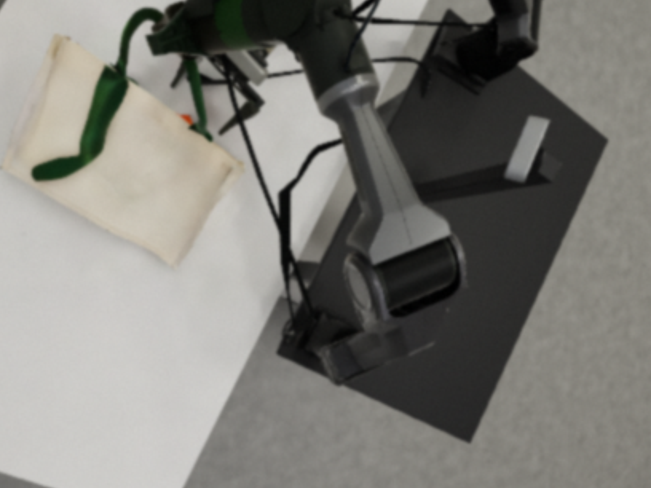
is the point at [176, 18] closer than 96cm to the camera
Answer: yes
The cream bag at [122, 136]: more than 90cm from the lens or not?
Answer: no
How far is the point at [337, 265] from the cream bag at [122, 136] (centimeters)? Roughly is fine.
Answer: 43
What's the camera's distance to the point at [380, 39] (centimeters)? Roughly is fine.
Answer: 95
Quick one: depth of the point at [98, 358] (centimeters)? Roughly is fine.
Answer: 74
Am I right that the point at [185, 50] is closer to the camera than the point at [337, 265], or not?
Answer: yes
